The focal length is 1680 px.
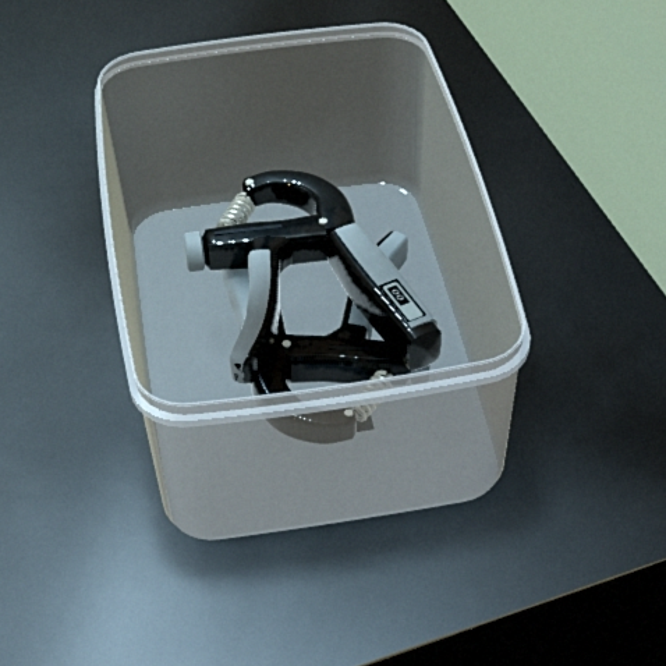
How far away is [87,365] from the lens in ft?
2.931

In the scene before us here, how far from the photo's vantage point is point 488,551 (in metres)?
0.802

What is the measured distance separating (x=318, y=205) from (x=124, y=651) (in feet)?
0.876

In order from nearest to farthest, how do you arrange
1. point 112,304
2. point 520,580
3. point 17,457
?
point 520,580 < point 17,457 < point 112,304

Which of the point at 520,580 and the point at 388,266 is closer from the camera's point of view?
the point at 520,580

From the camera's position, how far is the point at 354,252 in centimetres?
87.1

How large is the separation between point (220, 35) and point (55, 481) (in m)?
0.375

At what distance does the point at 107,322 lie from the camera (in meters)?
0.915

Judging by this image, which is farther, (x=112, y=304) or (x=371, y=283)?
(x=112, y=304)

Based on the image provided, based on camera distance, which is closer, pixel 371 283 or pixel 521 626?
pixel 521 626

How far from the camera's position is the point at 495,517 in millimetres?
815

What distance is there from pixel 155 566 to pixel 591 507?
0.213 metres

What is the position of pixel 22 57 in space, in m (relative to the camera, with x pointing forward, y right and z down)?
(1.083, -0.199, -0.176)

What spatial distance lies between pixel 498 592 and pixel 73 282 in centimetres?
30.9

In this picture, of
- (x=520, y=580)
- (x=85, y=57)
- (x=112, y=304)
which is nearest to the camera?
(x=520, y=580)

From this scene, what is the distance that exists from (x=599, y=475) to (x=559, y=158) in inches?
9.60

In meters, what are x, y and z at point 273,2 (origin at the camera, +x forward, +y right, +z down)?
(1.119, -0.039, -0.220)

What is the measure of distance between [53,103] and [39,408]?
0.254m

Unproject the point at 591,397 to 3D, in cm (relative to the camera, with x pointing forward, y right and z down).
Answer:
(86.8, 13.4, 3.4)

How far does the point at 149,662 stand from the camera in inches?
30.06

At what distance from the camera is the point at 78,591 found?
2.599 feet

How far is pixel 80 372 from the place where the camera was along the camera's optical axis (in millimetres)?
890

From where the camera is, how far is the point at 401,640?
76.8 centimetres
